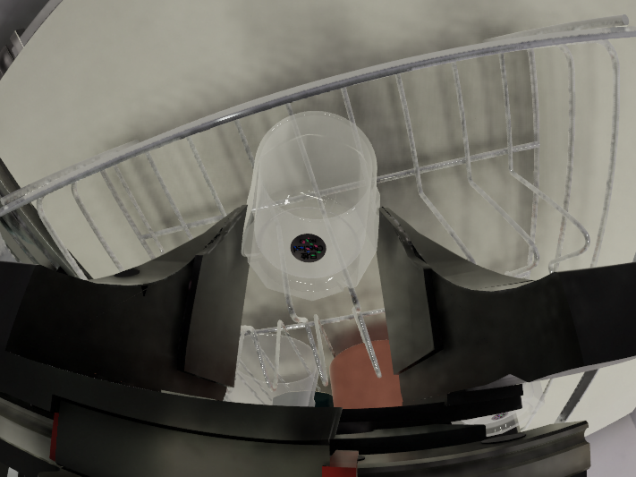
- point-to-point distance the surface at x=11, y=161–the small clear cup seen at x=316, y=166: 29.0 centimeters
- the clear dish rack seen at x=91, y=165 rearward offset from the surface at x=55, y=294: 5.9 centimeters
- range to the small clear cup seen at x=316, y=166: 12.1 centimeters
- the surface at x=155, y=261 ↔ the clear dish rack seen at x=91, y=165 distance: 4.6 centimeters
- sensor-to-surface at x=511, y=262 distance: 26.4 centimeters
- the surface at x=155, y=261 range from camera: 8.7 centimeters
